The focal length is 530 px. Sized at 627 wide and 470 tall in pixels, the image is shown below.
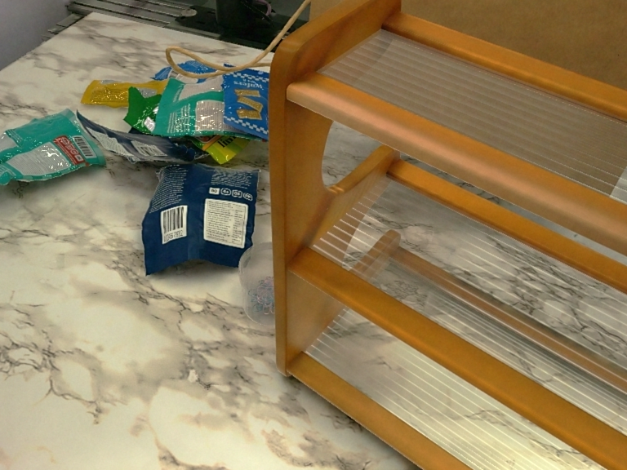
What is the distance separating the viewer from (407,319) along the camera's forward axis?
12.58 inches

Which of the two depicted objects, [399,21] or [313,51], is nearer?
[313,51]

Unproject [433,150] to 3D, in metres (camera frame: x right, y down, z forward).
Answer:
(0.050, -0.035, 0.219)

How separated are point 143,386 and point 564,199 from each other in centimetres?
37.8

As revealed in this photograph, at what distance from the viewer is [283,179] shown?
28.8cm

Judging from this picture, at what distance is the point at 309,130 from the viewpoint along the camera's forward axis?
0.28 m

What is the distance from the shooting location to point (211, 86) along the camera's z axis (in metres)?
0.66

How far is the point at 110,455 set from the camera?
41.3cm

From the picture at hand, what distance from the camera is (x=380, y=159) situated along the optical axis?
0.40m

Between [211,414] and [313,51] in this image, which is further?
[211,414]

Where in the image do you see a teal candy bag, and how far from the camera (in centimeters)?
(41, 152), 62.1 centimeters

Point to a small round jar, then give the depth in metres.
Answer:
(260, 314), 0.487 metres

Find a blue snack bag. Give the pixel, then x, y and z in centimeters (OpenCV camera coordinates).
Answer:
[209, 218], at (-10.5, -1.7, 53.4)

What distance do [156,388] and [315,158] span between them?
0.27 meters

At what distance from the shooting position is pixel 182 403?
17.50 inches

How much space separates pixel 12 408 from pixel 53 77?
528mm

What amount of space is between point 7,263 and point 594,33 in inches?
22.67

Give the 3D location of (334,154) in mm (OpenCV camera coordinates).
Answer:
(27, -104, 685)

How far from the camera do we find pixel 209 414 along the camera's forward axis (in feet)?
1.44

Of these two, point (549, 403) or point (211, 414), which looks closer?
point (549, 403)
